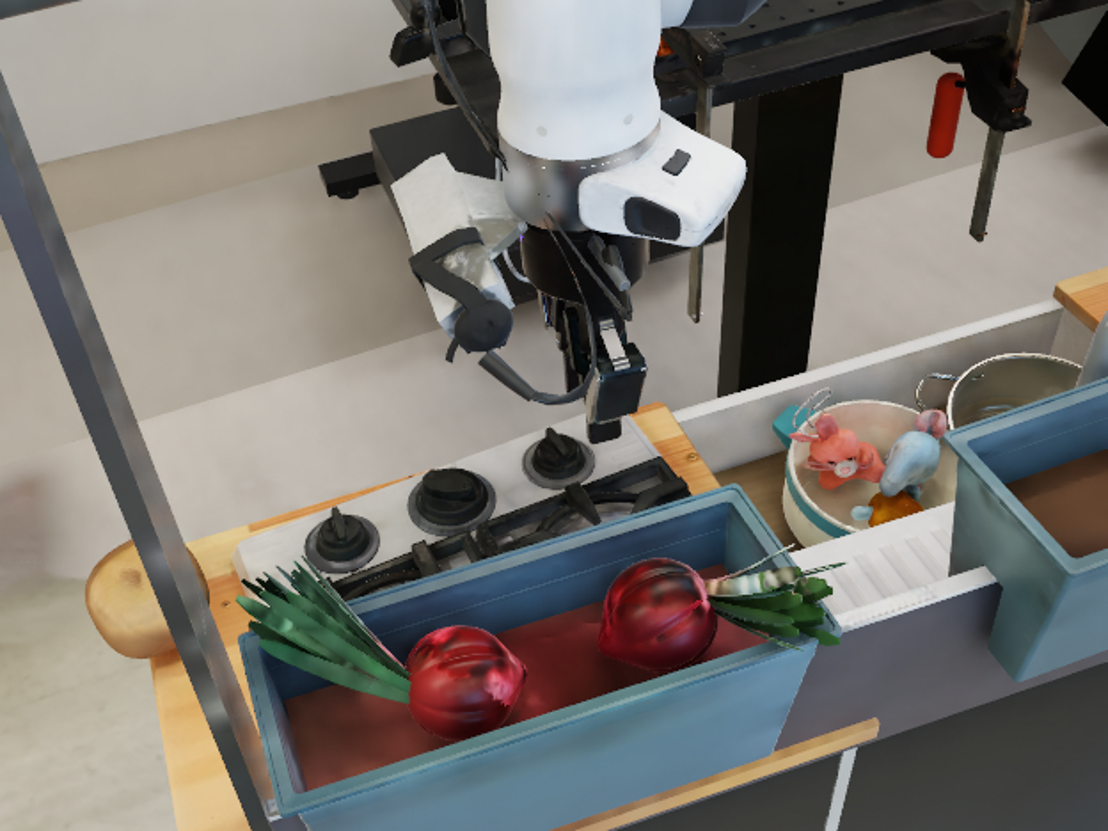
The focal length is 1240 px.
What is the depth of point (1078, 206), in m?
1.942
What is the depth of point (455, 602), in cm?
60.6
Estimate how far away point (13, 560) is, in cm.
165.4
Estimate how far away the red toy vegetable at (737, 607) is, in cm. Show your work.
Actual size ~ 10.2 cm
Opposite edges: (601, 621), (821, 599)
Size in the image = sqrt((821 - 601)**2 + (621 - 599)**2) = 221 px
Distance from the camera = focal length * actual size / size in the image = 1240 * 10.2 / 221 = 57.2 cm
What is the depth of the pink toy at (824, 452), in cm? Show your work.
Actual size ~ 4.5 cm
Opposite edges: (804, 468), (853, 432)
Size in the image = sqrt((853 - 804)**2 + (468 - 432)**2) = 61 px
Distance from the camera = focal length * actual size / size in the image = 1240 * 4.5 / 61 = 91.5 cm
